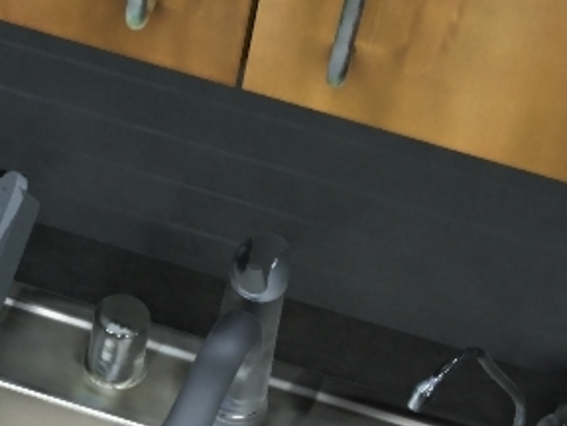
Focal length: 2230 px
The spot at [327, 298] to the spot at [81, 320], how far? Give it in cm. about 20 cm
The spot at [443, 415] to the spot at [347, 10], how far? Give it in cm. about 67 cm
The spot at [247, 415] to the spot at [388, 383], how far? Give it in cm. about 13 cm
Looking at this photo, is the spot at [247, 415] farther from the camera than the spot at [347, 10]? yes
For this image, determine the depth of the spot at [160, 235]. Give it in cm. about 176 cm
